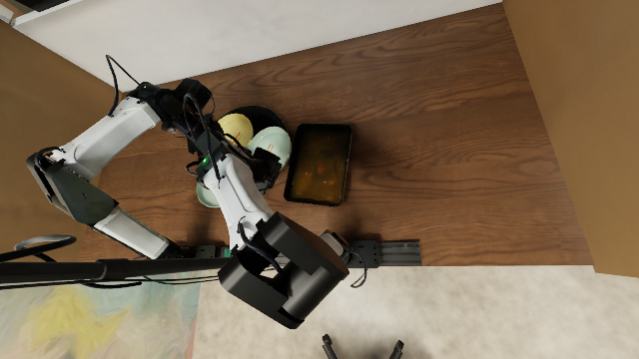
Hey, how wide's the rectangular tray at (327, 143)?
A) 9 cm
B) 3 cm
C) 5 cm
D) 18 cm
D
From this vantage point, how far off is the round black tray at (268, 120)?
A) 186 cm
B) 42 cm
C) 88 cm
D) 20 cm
C
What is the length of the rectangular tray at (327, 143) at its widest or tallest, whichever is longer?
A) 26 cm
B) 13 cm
A
